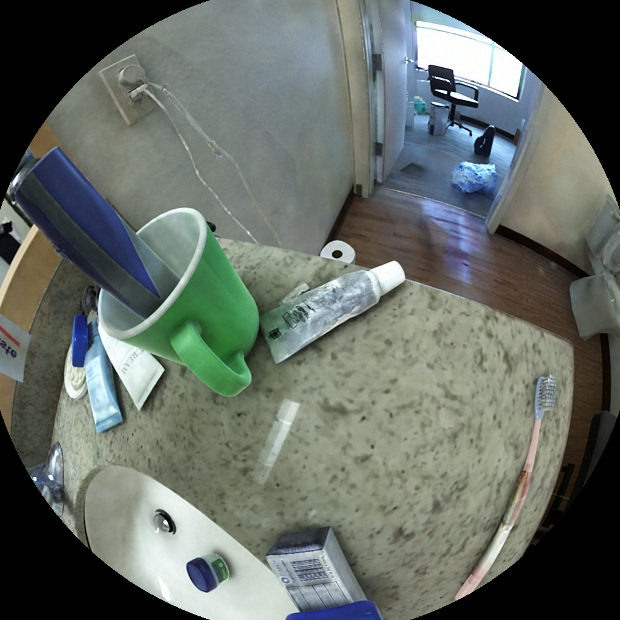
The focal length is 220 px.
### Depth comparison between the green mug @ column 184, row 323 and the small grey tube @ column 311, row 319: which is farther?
The small grey tube.

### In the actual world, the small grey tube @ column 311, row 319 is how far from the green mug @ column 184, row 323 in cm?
7.8 cm.

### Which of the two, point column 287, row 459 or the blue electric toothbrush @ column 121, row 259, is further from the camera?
Point column 287, row 459.

